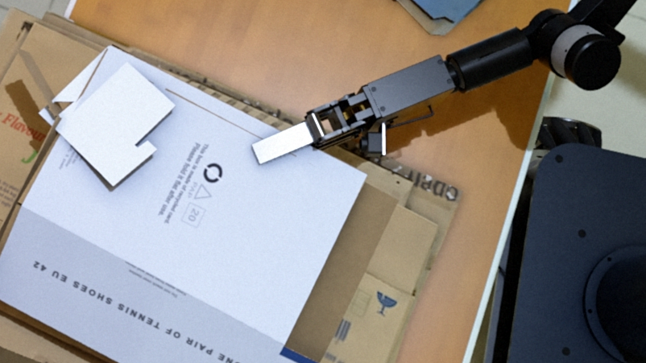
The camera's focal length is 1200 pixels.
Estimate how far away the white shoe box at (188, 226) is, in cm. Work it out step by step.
True span ≈ 29.9 cm
Edge pixels: (119, 362), (246, 113)
Apparent span = √((246 − 119)² + (362 − 113)²) = 280 px
Distance from the camera = focal length × true span / apparent span = 1200 × 29.9 / 280 = 128.1 cm
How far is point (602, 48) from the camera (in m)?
1.25
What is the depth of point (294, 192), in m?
1.28
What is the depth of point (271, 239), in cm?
126.5
